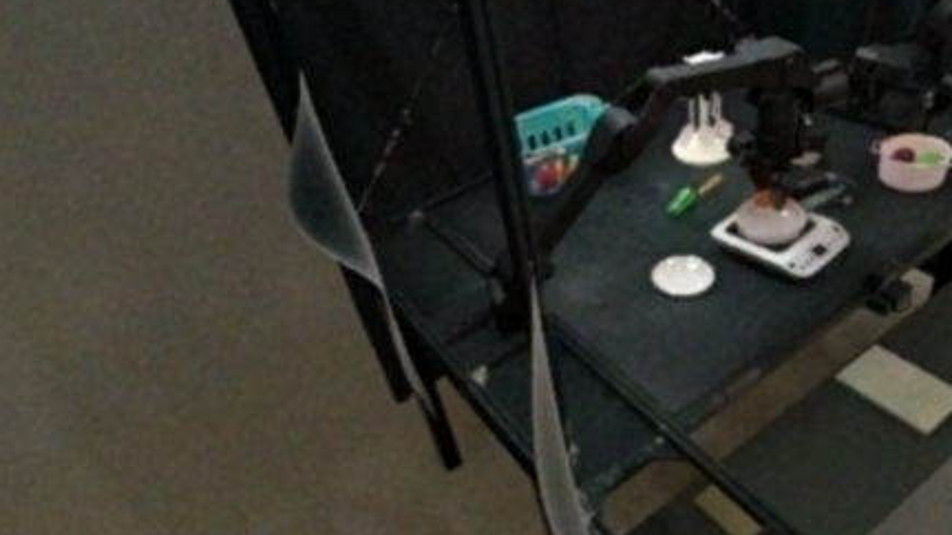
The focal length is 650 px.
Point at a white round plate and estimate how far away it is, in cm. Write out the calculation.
Position in the image: (670, 275)
Endpoints: (651, 275), (712, 275)
Span in the image = 712 - 651 = 61 px
Actual span ≈ 10.0 cm
Depth = focal length * actual span / span in the image = 650 * 10.0 / 61 = 106.6 cm
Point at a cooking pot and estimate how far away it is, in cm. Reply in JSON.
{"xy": [933, 177], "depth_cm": 114.7}
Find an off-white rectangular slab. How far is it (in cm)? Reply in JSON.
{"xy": [908, 394], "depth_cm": 98.6}
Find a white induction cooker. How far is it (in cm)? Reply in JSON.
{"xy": [824, 237], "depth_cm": 107.4}
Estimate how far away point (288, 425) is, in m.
2.029
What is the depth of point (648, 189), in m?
1.334
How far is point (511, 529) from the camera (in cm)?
161.9
